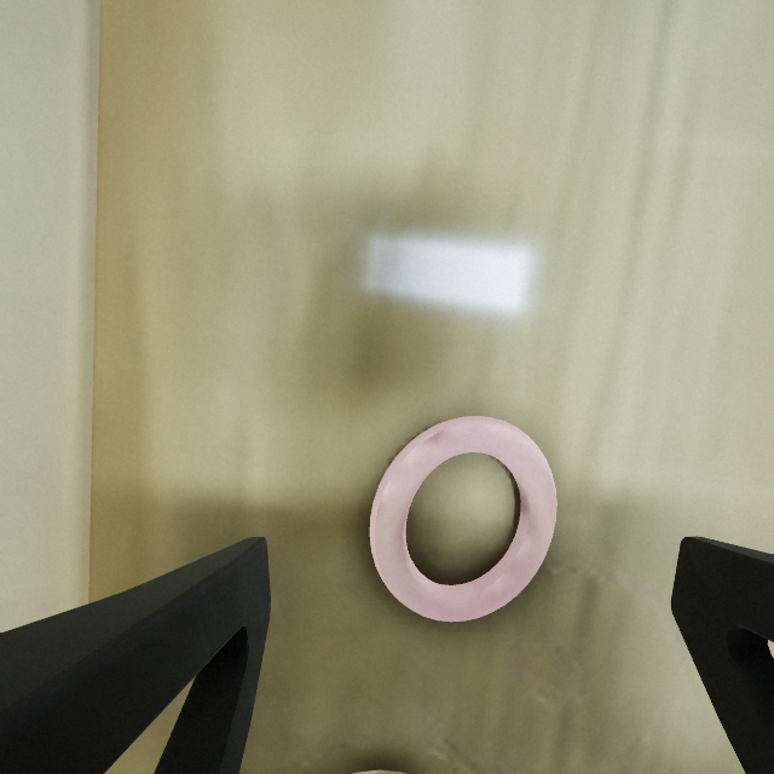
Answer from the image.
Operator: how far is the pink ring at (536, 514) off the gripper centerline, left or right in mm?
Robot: 18 right
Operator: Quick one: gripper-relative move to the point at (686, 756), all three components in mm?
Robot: 57 right / 66 down / 22 forward
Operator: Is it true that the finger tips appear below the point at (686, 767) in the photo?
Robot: no
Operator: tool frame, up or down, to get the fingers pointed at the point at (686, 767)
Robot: down
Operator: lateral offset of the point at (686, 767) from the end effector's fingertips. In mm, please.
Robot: 57 right
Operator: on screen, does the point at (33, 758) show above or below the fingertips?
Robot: below
